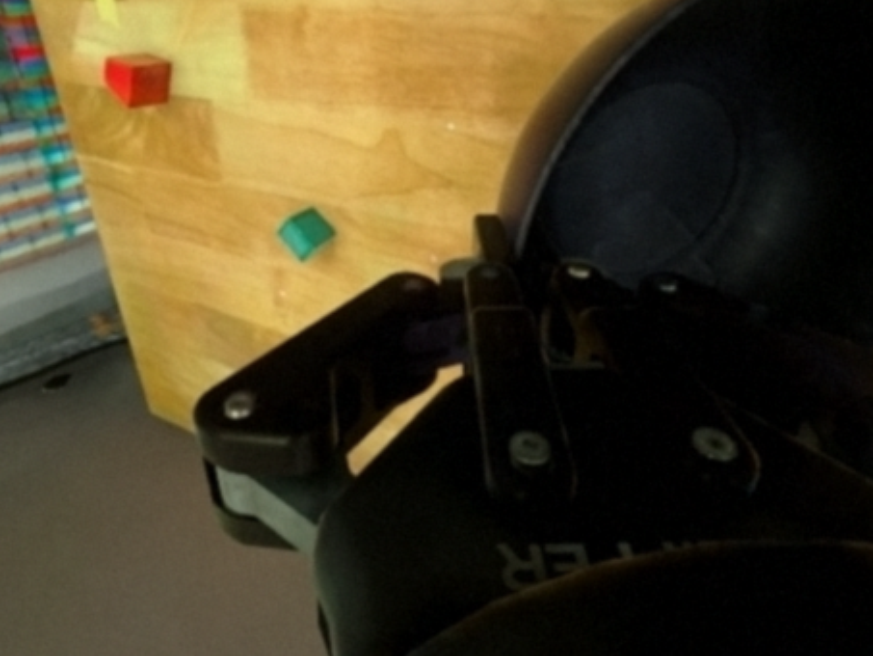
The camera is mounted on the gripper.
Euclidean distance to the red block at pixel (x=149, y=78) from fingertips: 0.414 meters
